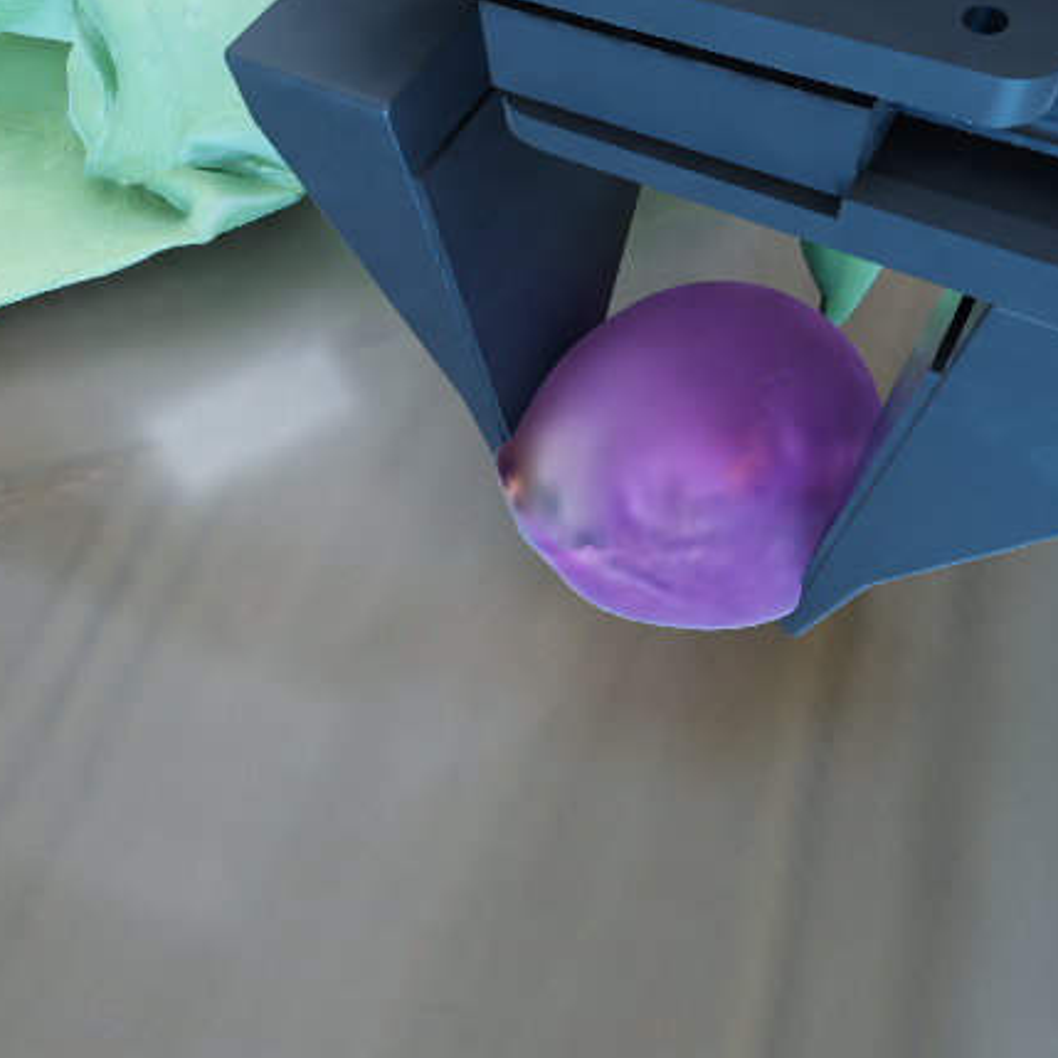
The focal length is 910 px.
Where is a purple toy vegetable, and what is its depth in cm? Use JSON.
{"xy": [664, 459], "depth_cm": 10.7}
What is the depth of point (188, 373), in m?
0.204
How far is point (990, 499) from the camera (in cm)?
7.8
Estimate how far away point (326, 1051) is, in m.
0.146
